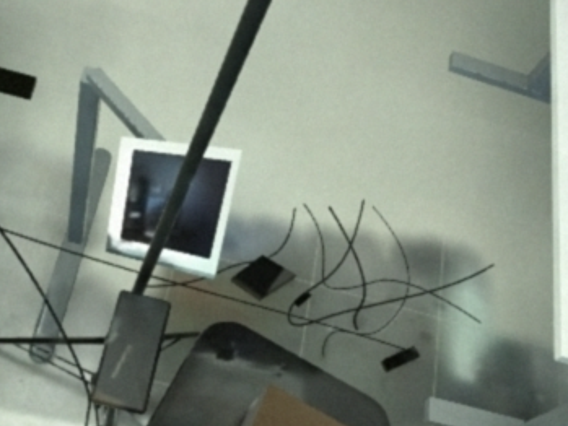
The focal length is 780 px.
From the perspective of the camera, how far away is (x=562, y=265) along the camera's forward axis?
5.270 ft

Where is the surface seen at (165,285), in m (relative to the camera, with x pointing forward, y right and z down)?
(2.128, -0.325, 0.200)

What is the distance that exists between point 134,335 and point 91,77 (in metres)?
0.537

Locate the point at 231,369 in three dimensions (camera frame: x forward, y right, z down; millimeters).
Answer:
(1553, -104, 317)

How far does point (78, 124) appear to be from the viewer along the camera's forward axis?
1.642 m

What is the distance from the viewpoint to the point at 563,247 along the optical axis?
1.630 meters

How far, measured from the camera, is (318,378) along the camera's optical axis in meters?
1.595

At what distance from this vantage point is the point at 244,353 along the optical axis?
1577mm

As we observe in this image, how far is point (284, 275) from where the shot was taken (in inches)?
87.12

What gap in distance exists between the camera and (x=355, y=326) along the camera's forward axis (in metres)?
2.230

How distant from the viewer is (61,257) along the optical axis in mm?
2063

